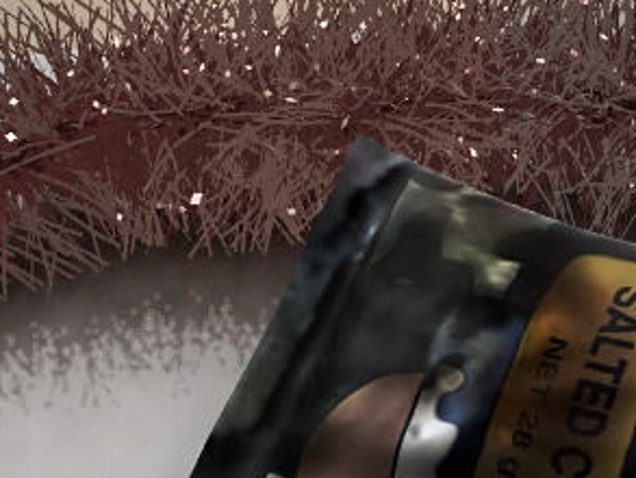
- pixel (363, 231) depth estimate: 731 millimetres
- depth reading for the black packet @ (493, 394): 678 millimetres
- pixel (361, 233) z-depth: 731 millimetres
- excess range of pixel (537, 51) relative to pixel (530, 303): 115 millimetres
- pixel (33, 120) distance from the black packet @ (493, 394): 194 millimetres
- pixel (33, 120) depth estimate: 814 millimetres
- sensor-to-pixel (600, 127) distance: 813 millimetres
